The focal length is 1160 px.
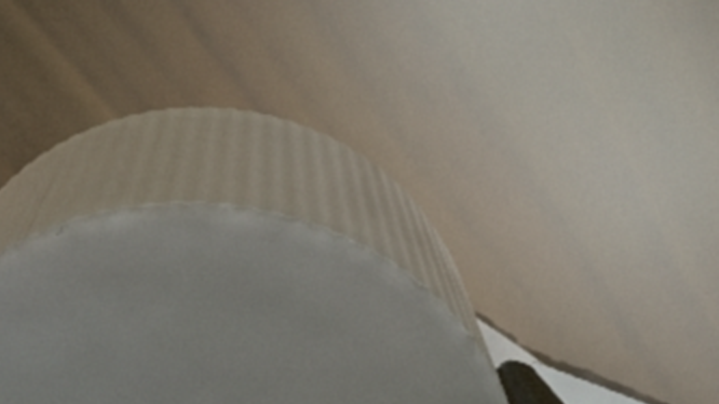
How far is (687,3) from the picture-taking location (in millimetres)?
159

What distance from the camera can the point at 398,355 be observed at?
61 mm

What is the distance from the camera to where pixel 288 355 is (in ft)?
0.197

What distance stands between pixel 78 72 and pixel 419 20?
0.046 m

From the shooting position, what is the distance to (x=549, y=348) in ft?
0.578

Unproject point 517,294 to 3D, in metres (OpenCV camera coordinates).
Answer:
(0.023, 0.014, 0.172)

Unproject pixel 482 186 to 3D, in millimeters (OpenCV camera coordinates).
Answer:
(17, -2, 166)

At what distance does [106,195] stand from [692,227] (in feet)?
0.416

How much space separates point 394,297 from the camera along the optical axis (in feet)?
0.195

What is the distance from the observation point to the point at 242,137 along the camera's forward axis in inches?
2.69

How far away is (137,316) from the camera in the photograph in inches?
2.31

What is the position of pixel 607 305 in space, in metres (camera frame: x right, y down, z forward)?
(0.036, 0.015, 0.174)

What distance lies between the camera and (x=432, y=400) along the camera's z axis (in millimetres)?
62

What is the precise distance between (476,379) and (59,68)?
107mm

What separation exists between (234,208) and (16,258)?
1.1cm

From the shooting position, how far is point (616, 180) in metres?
0.167
